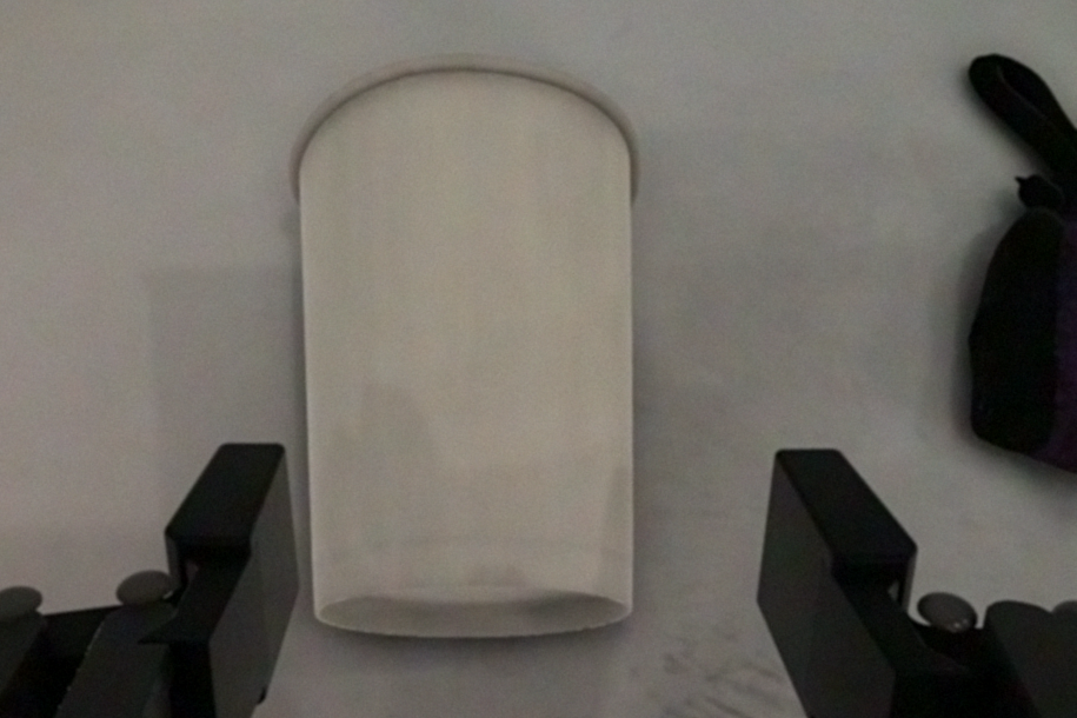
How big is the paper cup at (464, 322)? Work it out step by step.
Physical size ≈ 10.4 cm
Endpoints: (464, 53), (464, 636)
Size in pixels = 636 - 53 = 583 px
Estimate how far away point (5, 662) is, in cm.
7.0
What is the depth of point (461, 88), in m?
0.156
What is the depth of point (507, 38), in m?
0.264
